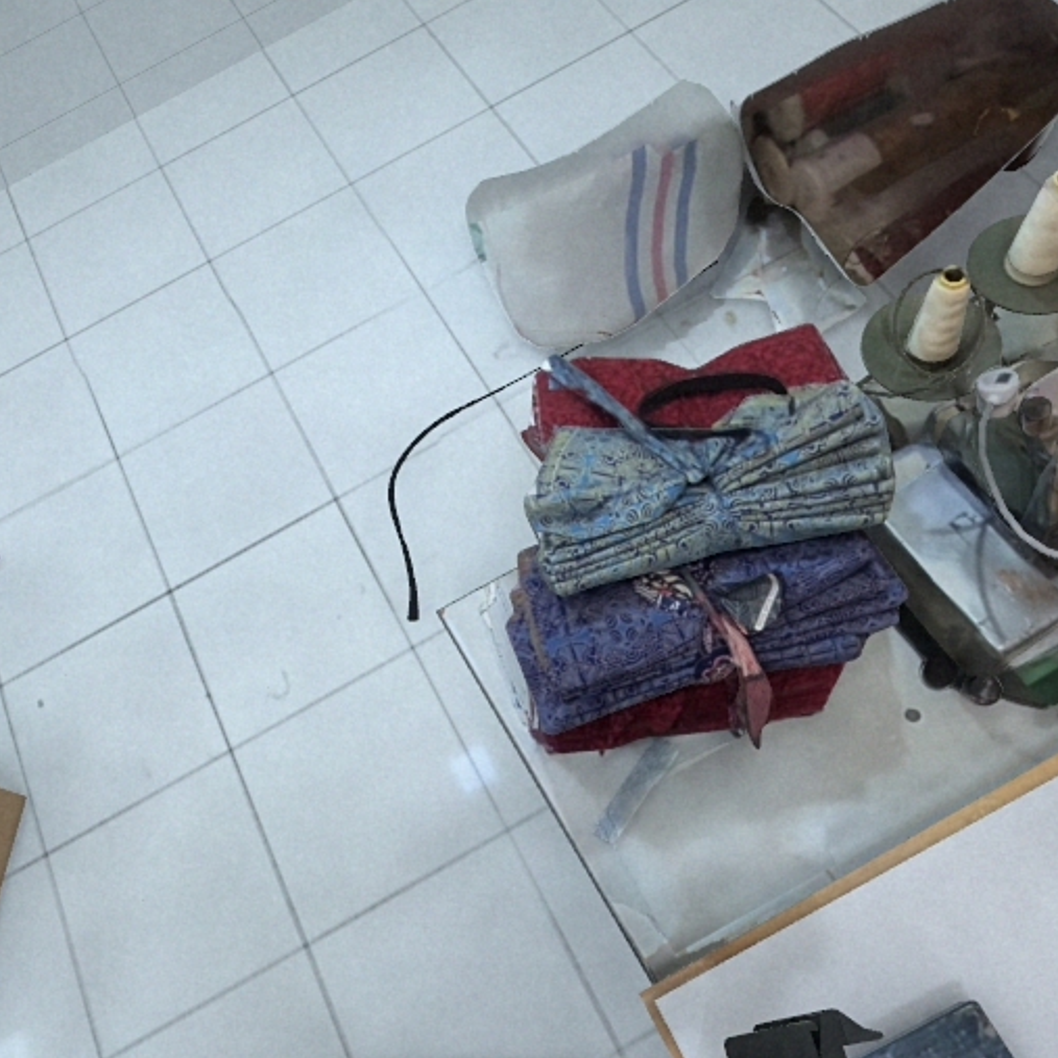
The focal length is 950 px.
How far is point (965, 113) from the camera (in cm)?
160.7
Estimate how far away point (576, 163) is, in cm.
184.9
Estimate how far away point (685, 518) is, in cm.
76.0
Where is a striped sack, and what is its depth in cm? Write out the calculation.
Location: (647, 207)
Endpoints: (490, 287), (742, 159)
Apparent size = √((742 - 490)² + (287 - 159)²) = 283 px
True size ≈ 55.8 cm
Depth = focal length · true size / apparent size = 950 · 55.8 / 283 = 187.3 cm
